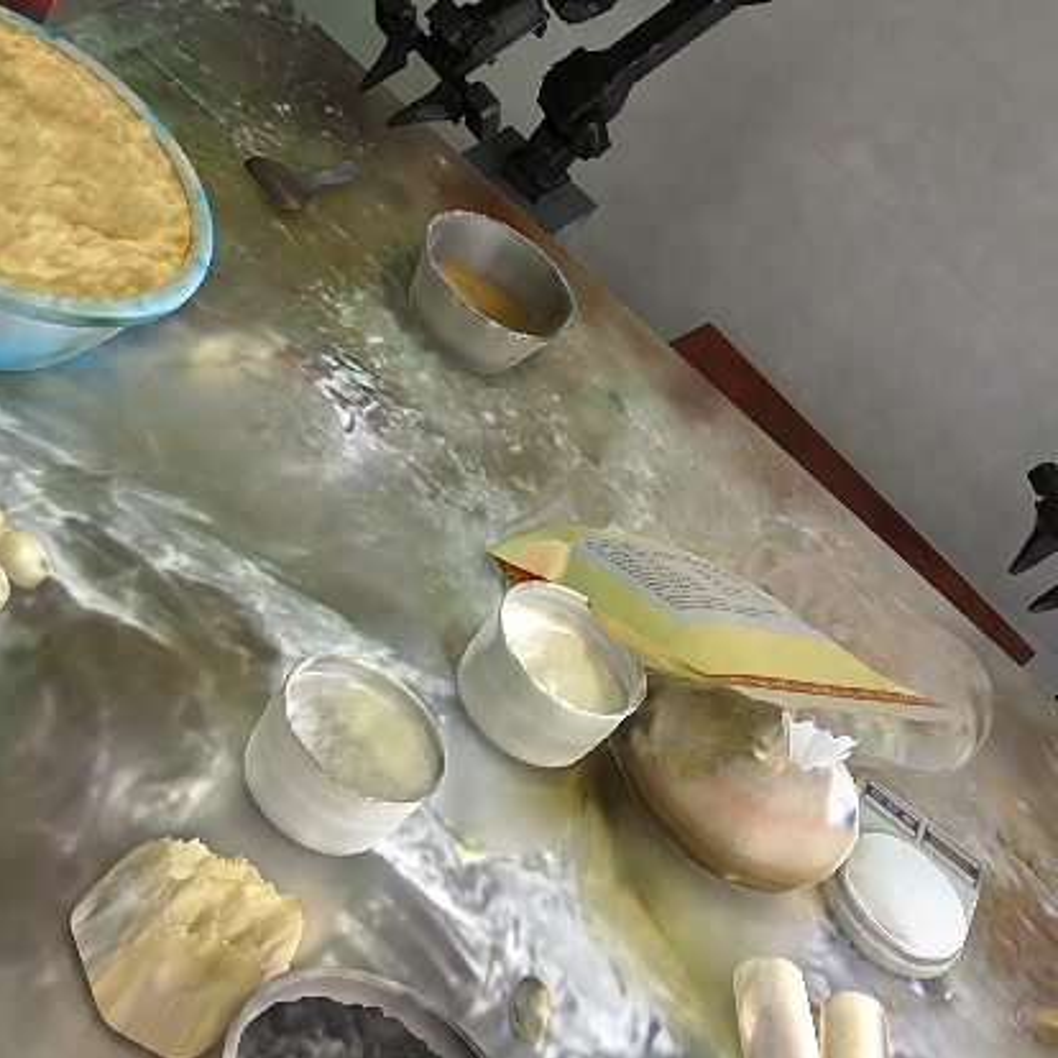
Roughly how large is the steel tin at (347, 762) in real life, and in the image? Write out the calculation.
Real size ≈ 15.0 cm
Endpoints: (277, 692), (404, 819)
Size in pixels = √((404 - 277)² + (819 - 692)²) = 180 px
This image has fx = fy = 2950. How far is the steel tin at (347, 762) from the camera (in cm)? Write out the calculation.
Distance from the camera = focal length × real size / size in pixels = 2950 × 15.0 / 180 = 245.8 cm
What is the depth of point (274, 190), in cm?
306.6
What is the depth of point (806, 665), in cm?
266.8
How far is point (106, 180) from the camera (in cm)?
272.6
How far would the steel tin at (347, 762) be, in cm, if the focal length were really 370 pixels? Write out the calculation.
Distance from the camera = focal length × real size / size in pixels = 370 × 15.0 / 180 = 30.8 cm
